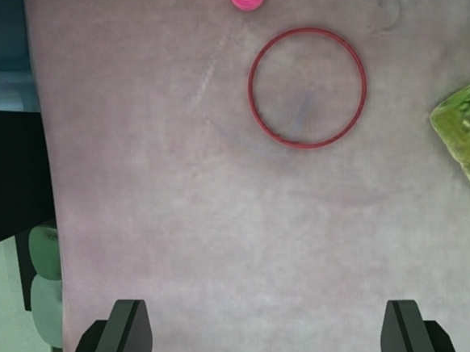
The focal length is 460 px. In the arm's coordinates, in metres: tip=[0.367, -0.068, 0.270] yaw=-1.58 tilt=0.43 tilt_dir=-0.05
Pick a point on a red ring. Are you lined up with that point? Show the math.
Red ring: at (283, 141)
Going straight down, the gripper lands at: (264, 179)
Offset right in the image ≈ 0.020 m
Offset up in the image ≈ 0.037 m
Image right, in the arm's axes = (cos(yaw), sin(yaw)) = (cos(-1.58), sin(-1.58)) = (-0.009, -1.000)
Image up, in the arm's axes = (-sin(yaw), cos(yaw)) = (1.000, -0.009)
Move = offset right × image right + offset up × image up = 0.020 × (-0.009, -1.000) + 0.037 × (1.000, -0.009) = (0.037, -0.020) m
Goal = tip + move = (0.367, -0.068) + (0.037, -0.020) = (0.404, -0.088) m
Length of the move = √(0.037² + (-0.020)²) = 0.042 m
Lined up (within 0.02 m)? 0.042 ≥ 0.02, so no
